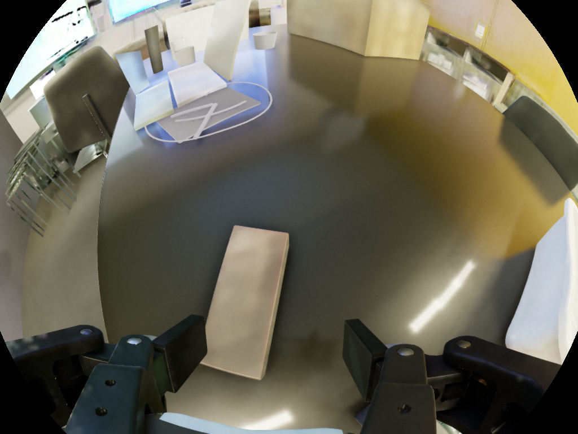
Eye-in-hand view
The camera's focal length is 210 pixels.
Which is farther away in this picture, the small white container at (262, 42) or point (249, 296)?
the small white container at (262, 42)
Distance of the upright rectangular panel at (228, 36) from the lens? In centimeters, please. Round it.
about 38 cm
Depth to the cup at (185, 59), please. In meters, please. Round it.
about 0.54 m
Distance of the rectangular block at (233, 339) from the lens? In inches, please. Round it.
about 5 in
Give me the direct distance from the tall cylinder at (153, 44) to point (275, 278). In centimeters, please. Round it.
about 85 cm
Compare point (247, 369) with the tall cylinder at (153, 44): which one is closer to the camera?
point (247, 369)
